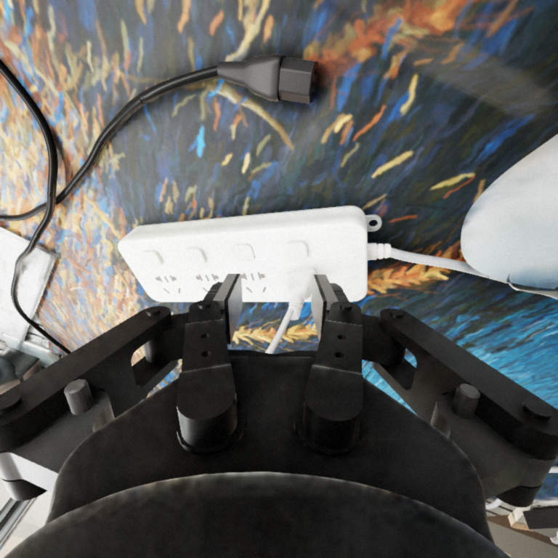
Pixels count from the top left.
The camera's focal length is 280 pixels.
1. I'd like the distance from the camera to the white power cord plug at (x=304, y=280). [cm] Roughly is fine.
20 centimetres.
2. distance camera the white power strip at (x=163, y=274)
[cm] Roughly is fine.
25 centimetres.
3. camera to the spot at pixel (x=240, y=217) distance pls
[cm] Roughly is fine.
22 centimetres.
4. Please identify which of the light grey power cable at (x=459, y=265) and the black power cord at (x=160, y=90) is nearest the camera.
The black power cord.
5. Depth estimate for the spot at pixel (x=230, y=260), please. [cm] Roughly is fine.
22 centimetres.
